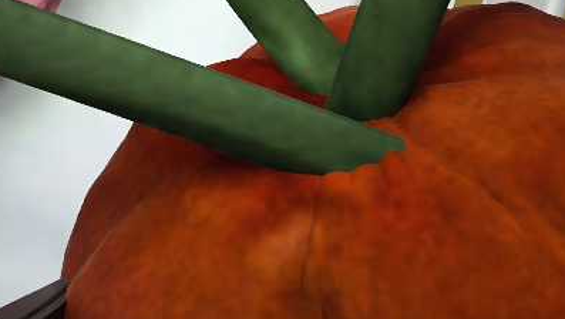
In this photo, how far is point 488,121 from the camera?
0.093m

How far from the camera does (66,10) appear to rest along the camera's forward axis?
343mm

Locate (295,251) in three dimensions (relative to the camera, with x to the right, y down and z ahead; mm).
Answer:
(1, 8, 92)

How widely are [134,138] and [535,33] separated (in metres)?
0.042

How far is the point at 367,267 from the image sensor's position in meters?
0.088

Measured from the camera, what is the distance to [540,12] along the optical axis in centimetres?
10.9

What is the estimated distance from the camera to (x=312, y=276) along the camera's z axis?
0.091 m

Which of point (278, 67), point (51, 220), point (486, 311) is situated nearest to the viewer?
point (486, 311)

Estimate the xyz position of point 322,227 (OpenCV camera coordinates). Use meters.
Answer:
(0.003, 0.006, 0.091)

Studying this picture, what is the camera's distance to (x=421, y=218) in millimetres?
88

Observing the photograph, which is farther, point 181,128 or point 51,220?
point 51,220

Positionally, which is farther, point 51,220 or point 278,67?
point 51,220

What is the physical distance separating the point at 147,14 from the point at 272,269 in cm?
26.6

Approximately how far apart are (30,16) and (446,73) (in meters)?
0.038

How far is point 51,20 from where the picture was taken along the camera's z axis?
9.0 cm

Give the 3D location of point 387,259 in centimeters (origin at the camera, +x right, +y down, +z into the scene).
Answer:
(0.9, 0.8, 8.7)

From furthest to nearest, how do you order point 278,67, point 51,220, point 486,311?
point 51,220 > point 278,67 > point 486,311

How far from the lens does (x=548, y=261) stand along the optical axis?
0.086m

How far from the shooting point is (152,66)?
91 millimetres

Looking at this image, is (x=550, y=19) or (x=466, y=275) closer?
(x=466, y=275)
